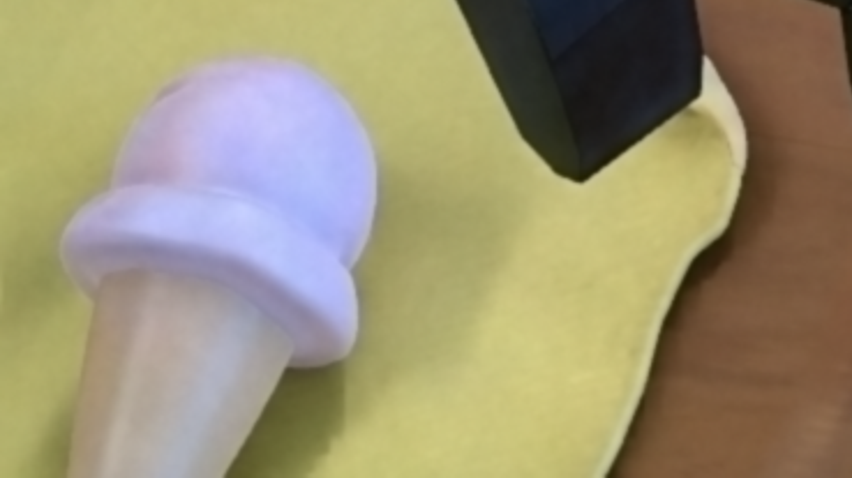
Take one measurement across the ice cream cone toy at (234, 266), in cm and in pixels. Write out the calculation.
Real size ≈ 3.9 cm
Opposite edges: (64, 266), (353, 266)
Size in pixels = 353 - 64 = 289 px
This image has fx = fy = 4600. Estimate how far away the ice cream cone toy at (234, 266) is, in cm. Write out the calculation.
Distance from the camera = focal length * real size / size in pixels = 4600 * 3.9 / 289 = 62.1 cm
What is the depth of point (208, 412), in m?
0.609
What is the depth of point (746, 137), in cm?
65.1
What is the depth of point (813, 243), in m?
0.633
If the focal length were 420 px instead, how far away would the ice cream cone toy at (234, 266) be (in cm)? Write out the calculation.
Distance from the camera = focal length * real size / size in pixels = 420 * 3.9 / 289 = 5.7 cm
